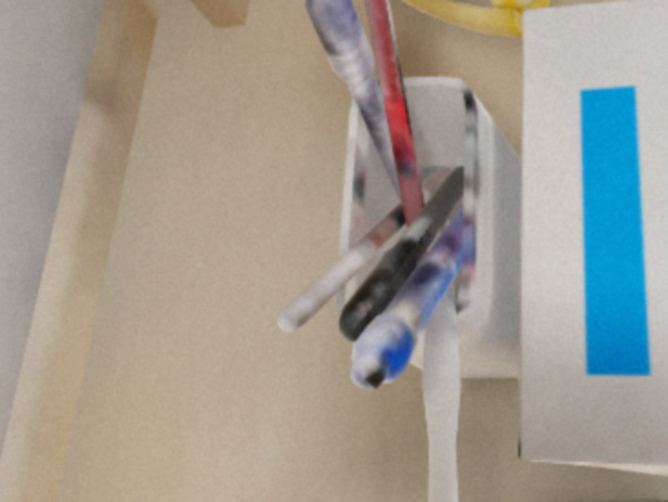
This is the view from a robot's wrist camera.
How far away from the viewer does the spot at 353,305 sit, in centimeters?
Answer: approx. 21.9 centimeters
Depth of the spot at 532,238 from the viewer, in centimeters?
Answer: approx. 26.4 centimeters
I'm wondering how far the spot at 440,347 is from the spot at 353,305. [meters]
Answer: approx. 0.024 meters
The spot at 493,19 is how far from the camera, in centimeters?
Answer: approx. 38.1 centimeters
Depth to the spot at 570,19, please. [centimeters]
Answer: approx. 28.0 centimeters
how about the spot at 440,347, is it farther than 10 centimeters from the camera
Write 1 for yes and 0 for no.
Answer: 1
